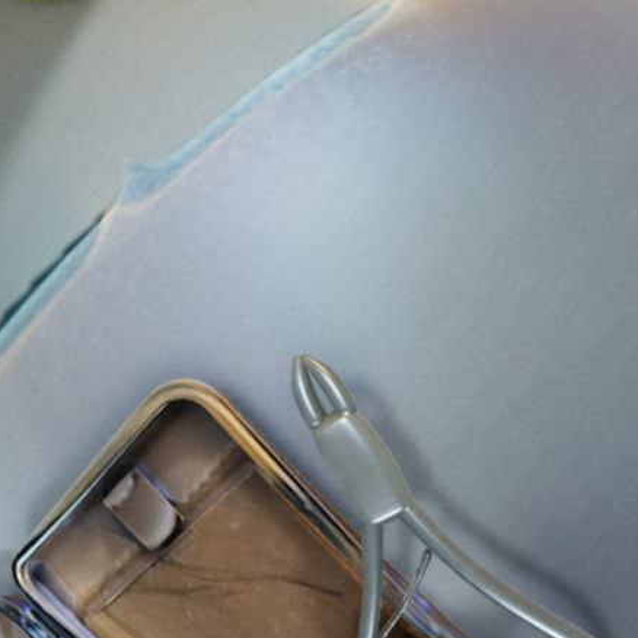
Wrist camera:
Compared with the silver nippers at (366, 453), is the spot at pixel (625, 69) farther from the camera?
Yes
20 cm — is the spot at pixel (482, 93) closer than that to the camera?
Yes
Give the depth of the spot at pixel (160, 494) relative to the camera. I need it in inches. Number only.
5.1
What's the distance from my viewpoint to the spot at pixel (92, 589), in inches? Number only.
5.3
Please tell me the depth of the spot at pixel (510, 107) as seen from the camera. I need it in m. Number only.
0.121
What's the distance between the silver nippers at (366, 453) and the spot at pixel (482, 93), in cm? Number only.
8.7
